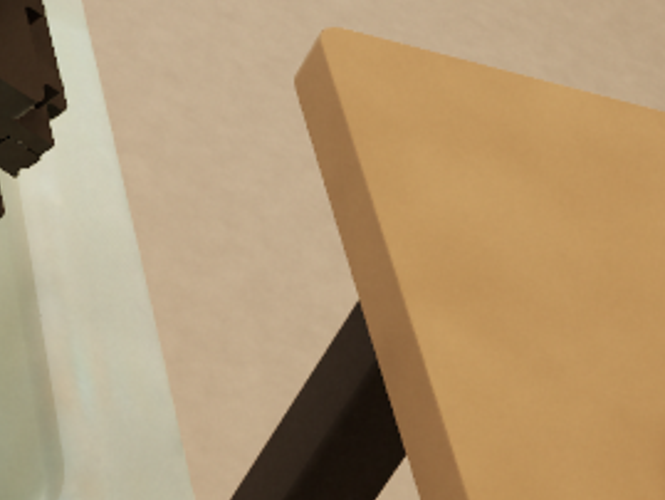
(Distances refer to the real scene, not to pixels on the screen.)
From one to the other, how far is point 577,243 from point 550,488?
0.415 feet

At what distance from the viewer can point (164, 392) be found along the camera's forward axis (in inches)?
20.49

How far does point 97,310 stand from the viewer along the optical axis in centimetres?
53.0

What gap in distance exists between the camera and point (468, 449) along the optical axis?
727mm

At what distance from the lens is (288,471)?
95.2cm

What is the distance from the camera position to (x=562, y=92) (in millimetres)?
903

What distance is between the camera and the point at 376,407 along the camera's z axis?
0.921 metres

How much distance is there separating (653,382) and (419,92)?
0.443 feet

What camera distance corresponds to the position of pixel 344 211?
0.813m

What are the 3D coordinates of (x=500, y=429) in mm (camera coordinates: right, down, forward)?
(49, 53, 741)

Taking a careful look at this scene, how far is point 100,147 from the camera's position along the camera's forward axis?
0.572 m

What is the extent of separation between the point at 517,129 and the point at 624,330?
9.6 centimetres

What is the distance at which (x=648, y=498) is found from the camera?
0.749 meters

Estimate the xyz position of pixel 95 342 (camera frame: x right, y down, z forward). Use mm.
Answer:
(-49, 19, 522)

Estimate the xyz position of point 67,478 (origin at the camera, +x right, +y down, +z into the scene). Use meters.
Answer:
(-0.052, 0.045, 0.491)
